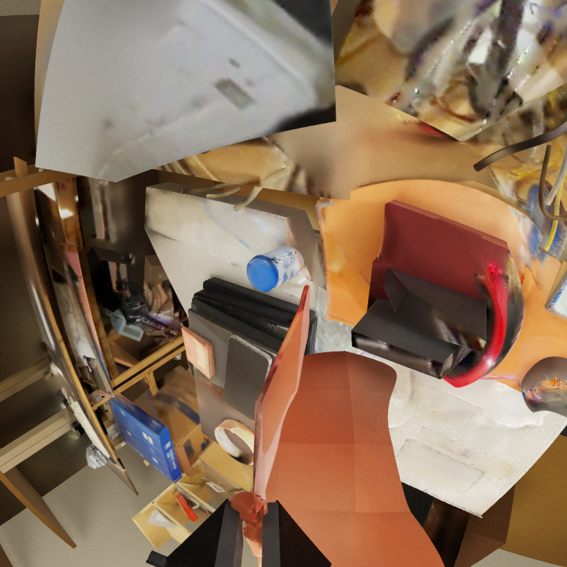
1. The laptop at (271, 320) is further than the surface at (204, 556) by how much (centimetres)?
40.4 cm
2. Note to self: check how much farther the blue box at (146, 443) is from the camera than the surface at (349, 558). Report lengths in centimetres.
108.2 cm
3. Find the distance between the dark angular block at (437, 306) and the camera. Report lengths in centimetres.
23.5 cm
4. Taking depth into account, what's the distance between the blue box at (146, 443) and the orange curved sheet at (342, 418) (centimetres)?
131.2 cm
5. Is it more than 50 cm from the camera to the orange curved sheet at (342, 418)? Reply YES or NO.
NO
6. What is the depth value of the surface at (463, 320) (centimetres)?
22.8 cm
7. Would the surface at (431, 333) be more than 50 cm from the camera in this shot? Reply YES or NO.
NO
